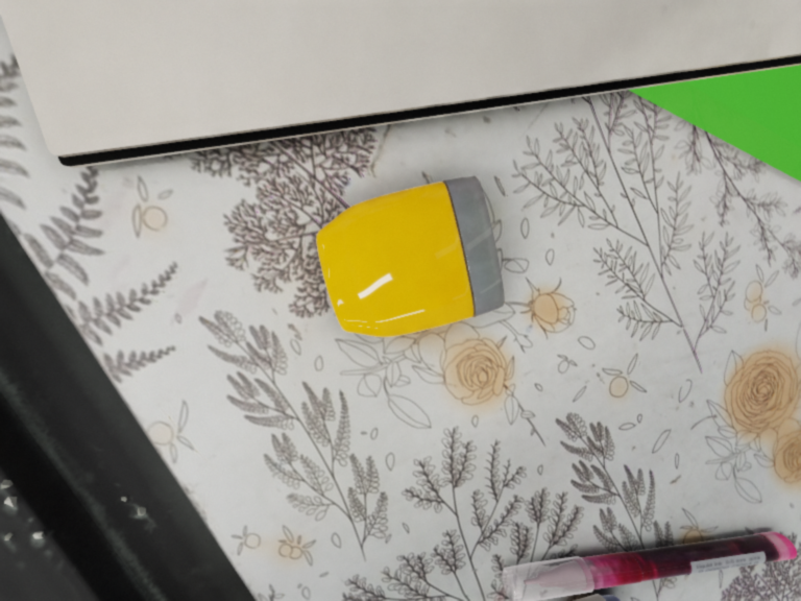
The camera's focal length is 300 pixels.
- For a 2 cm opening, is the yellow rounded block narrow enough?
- no
